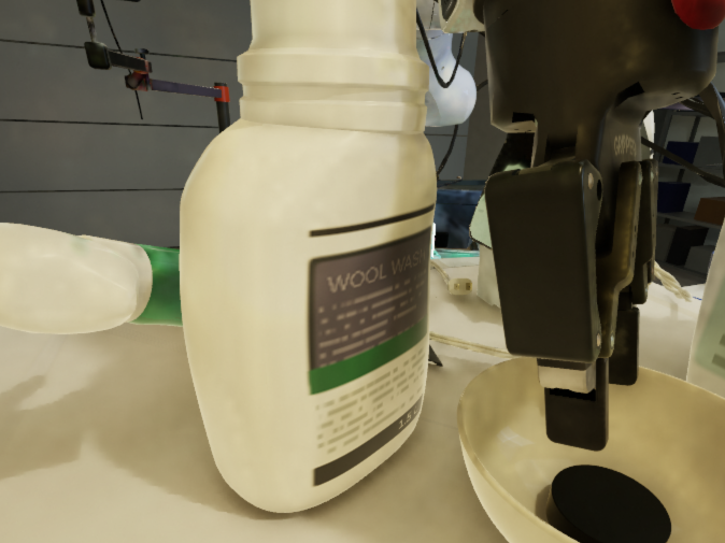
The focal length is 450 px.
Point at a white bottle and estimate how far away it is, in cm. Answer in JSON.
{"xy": [272, 398], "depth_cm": 17.3}
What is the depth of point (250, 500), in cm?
20.3
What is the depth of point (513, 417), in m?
0.243
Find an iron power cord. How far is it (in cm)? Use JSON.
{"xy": [456, 344], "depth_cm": 33.9}
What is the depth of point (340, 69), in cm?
14.5
